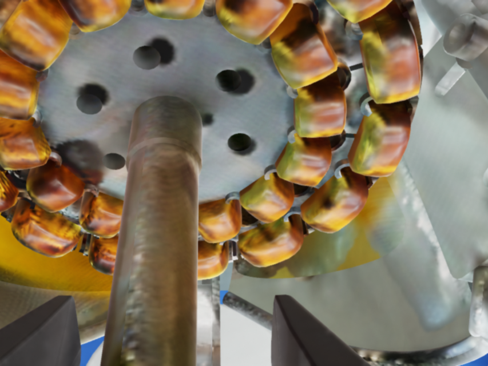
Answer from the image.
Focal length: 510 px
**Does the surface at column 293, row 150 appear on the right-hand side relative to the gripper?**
Yes

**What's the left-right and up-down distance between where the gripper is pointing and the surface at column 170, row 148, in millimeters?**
3 mm to the left, then 21 mm up

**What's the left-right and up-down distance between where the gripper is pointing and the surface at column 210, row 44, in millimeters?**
6 mm to the right, then 42 mm up

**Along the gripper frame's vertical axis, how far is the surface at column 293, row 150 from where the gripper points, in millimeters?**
13 mm up

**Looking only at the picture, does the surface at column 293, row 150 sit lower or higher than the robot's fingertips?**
Higher

